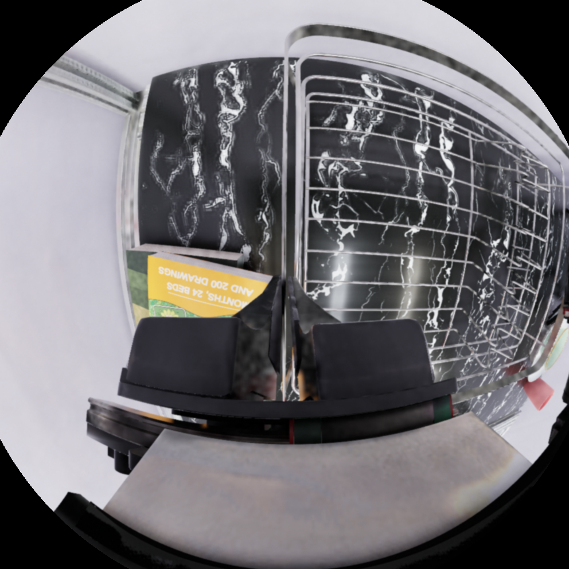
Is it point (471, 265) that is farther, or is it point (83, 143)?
point (471, 265)

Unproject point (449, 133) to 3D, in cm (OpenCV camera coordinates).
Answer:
(20.7, -19.0, 17.5)

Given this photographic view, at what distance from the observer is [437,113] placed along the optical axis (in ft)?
0.550

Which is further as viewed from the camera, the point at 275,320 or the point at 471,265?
the point at 471,265

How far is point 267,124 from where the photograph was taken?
0.620ft

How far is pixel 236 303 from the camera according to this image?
19.3 cm

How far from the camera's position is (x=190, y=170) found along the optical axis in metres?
0.206

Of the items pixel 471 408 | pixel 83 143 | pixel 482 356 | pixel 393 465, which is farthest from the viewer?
pixel 471 408

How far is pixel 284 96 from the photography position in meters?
0.089

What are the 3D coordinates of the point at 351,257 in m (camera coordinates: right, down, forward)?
(0.074, -0.030, 0.234)

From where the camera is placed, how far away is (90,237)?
0.680 ft

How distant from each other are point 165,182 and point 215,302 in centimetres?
15.4

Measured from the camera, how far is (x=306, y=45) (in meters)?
0.143

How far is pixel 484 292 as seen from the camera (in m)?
0.242

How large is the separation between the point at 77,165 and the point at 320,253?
322 millimetres

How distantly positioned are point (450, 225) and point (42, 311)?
489 millimetres

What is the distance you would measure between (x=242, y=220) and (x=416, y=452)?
0.762 ft

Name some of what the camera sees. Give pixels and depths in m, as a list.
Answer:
- silver wire dish rack (300,125): 0.122 m
